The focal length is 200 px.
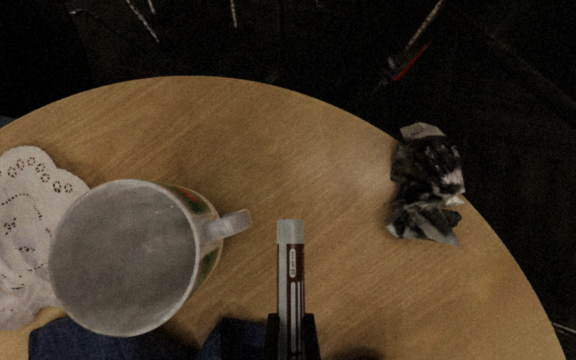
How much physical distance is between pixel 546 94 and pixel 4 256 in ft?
1.959

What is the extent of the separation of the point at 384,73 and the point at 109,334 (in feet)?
1.236

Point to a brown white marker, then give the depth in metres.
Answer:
(293, 339), 0.110 metres

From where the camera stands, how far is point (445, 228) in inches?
7.57

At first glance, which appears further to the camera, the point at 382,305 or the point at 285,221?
the point at 382,305

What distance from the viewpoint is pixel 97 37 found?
1.054m

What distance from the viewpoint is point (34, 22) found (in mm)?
416

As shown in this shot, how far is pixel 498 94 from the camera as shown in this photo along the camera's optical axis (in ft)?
3.203

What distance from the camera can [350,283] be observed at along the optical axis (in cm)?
23.3

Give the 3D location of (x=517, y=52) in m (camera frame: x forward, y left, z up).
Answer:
(0.177, -0.202, 0.113)

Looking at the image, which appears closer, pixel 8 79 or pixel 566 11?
pixel 566 11

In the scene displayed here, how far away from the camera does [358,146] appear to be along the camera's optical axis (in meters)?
0.246

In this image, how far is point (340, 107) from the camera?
607 mm

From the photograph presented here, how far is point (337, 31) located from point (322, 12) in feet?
2.287

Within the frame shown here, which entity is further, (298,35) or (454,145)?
(298,35)

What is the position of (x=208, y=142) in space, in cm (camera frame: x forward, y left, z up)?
(25.3, 10.0, 4.7)

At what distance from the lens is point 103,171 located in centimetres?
25.4

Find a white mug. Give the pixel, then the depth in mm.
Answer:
[154,230], 237 mm

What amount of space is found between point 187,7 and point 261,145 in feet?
4.196
